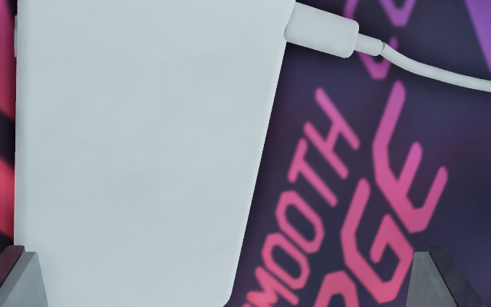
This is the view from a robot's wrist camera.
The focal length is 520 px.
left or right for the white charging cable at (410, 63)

Right, I think.

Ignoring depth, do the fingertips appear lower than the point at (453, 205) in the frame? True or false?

True.

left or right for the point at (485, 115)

Right, I think.

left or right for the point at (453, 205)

Right, I think.

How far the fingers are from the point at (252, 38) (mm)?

About 66 millimeters straight-line.

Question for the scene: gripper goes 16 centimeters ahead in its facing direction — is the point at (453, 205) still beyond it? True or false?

False.

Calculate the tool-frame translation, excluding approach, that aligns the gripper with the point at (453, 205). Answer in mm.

The sideways and vertical offset from the gripper's axis to the point at (453, 205) is 88 millimeters right and 26 millimeters down.

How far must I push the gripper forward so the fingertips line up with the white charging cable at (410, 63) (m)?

Around 0.062 meters to go.

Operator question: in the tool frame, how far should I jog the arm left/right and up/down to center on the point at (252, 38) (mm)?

The alignment correction needed for the point at (252, 38) in the tool frame is 6 millimeters right and 49 millimeters up.

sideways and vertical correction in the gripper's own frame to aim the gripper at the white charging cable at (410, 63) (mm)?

Move the gripper 58 millimeters right and 37 millimeters up.

